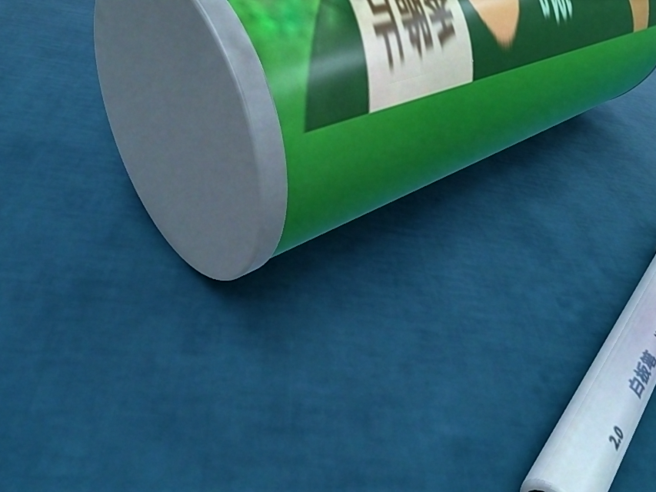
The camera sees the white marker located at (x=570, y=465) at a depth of 100 mm.
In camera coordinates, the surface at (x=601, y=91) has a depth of 185 mm.
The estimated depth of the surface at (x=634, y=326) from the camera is 131 mm.
